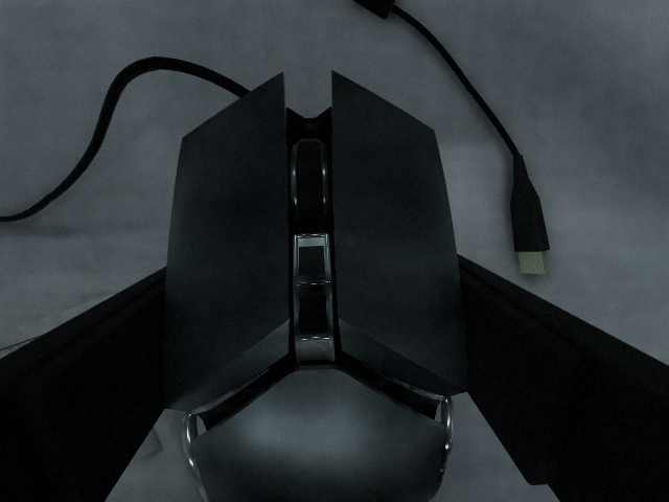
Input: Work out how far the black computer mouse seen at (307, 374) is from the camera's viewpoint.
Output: 53 mm
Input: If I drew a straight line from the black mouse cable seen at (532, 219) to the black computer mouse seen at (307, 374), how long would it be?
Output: 138 mm
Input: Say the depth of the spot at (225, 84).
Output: 73 mm
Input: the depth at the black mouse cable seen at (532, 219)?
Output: 136 mm
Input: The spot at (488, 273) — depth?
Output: 59 mm
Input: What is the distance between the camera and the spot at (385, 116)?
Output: 64 mm
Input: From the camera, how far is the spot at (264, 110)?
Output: 62 mm
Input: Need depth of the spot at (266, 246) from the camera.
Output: 54 mm
